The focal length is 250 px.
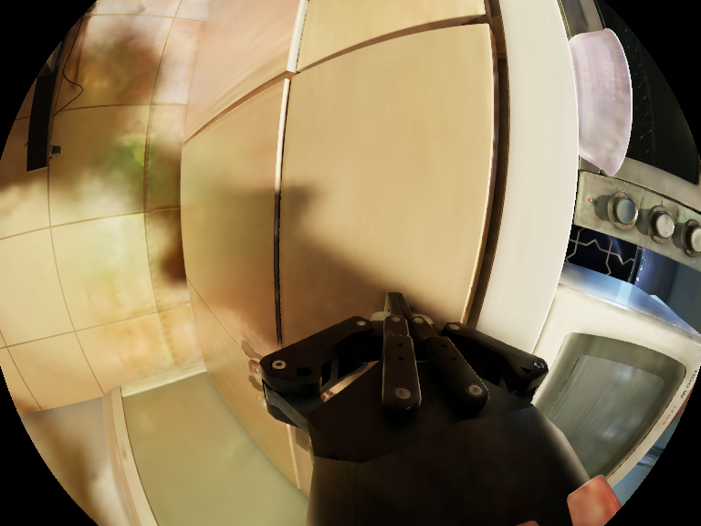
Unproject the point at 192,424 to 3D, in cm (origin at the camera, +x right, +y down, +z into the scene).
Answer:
(-51.5, 52.4, 58.6)

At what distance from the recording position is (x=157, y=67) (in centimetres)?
45.9

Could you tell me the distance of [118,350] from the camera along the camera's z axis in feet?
1.945

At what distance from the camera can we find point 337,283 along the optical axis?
0.689ft

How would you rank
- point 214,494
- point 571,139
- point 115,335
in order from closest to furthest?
point 571,139
point 214,494
point 115,335

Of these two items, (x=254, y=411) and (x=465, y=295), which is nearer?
(x=465, y=295)

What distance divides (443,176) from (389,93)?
72 millimetres

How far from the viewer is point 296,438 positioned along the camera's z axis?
0.352 meters

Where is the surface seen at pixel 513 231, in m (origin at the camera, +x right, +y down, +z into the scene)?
(0.084, -0.016, 0.111)

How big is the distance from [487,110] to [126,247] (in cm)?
92.8

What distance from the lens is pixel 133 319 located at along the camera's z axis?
2.086 ft

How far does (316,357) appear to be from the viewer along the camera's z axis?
89 mm

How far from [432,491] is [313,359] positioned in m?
0.066

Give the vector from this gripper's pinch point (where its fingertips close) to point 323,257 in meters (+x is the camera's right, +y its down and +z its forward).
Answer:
(-0.052, -0.033, 0.046)

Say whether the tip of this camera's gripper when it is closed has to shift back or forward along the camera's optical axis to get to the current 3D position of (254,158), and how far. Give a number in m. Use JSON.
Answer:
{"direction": "forward", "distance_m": 0.103}

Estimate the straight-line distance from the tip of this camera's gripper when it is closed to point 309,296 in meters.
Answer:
0.097

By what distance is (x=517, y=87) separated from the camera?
0.089 metres

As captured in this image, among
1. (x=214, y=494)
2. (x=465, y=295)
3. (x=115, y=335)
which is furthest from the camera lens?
(x=115, y=335)

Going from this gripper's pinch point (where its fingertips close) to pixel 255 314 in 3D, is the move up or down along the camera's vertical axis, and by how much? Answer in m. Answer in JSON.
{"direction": "down", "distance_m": 0.045}

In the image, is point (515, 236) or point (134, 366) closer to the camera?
point (515, 236)

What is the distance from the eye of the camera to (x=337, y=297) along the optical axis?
213 millimetres

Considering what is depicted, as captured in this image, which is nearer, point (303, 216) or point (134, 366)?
point (303, 216)

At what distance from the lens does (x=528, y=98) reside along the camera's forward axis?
87 mm

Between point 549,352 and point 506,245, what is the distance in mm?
223

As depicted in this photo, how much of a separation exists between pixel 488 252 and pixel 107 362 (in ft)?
3.680

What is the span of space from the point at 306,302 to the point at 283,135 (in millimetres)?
177

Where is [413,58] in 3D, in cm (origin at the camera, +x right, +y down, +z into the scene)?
(4.2, -13.6, 12.5)
